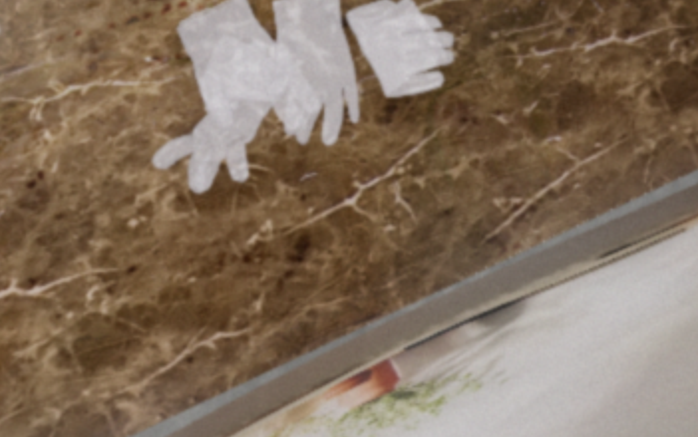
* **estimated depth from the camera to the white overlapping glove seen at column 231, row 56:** 924 millimetres
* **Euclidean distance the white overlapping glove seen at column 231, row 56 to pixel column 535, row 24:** 462 millimetres
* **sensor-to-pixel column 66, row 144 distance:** 924 millimetres
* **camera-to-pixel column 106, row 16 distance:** 930 millimetres
